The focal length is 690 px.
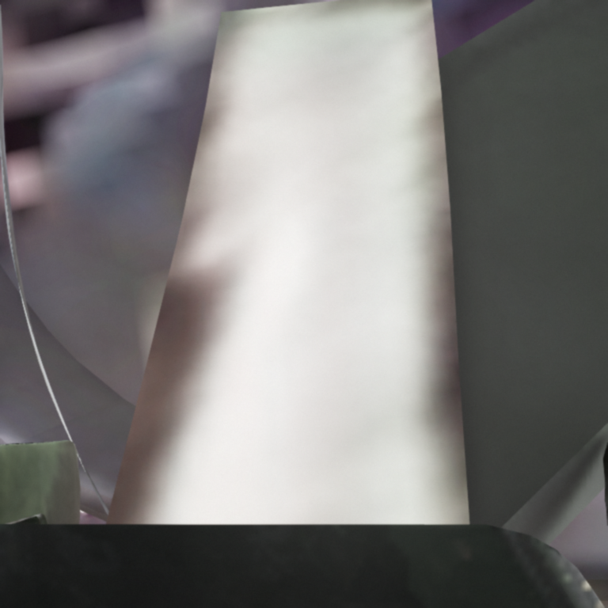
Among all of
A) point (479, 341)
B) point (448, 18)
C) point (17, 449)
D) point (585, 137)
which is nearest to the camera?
point (17, 449)

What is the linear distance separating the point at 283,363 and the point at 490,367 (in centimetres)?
3.2

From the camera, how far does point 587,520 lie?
0.163 m

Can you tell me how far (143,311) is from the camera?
0.218m

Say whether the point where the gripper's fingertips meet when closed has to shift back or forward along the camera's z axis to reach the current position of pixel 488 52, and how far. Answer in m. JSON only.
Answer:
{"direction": "forward", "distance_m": 0.048}

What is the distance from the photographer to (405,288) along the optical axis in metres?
0.104

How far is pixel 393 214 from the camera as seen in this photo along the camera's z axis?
0.112m

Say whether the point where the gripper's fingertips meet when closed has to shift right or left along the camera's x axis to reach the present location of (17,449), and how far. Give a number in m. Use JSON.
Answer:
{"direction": "left", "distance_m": 0.041}

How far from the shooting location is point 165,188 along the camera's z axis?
8.66 inches

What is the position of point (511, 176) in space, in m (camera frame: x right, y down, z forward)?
(0.039, -0.024, 0.130)

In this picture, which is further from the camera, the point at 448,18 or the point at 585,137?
the point at 448,18

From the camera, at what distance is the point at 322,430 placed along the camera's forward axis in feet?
0.305

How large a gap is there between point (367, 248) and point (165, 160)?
13.1 cm

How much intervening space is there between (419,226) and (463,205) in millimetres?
19

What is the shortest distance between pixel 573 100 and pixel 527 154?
0.022 metres

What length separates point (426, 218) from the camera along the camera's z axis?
111 mm

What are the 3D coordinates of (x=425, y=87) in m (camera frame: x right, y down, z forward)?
(0.022, -0.040, 0.128)

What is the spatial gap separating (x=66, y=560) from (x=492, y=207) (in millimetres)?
112

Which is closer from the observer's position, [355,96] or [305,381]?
[305,381]

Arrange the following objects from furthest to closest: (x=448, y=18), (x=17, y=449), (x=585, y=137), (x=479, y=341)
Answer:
1. (x=448, y=18)
2. (x=585, y=137)
3. (x=479, y=341)
4. (x=17, y=449)

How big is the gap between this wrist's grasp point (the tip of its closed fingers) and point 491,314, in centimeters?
3.5

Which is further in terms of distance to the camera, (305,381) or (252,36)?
(252,36)

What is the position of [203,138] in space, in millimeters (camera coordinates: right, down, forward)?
(-18, -30, 126)

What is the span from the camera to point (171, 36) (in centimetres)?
23.0

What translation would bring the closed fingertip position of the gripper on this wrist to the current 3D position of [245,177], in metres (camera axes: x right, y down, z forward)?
(-0.016, -0.049, 0.013)

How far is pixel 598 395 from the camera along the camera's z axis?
0.351ft

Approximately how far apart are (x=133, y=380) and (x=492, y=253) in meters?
0.129
